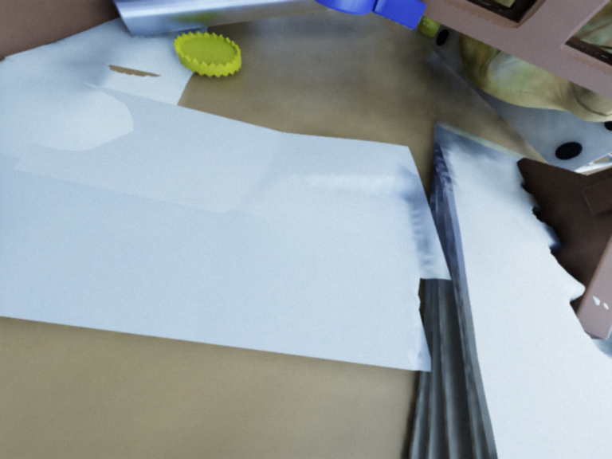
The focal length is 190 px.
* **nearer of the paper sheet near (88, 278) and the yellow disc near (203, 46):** the paper sheet
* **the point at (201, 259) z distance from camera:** 2.3 inches
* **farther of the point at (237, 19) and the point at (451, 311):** the point at (237, 19)
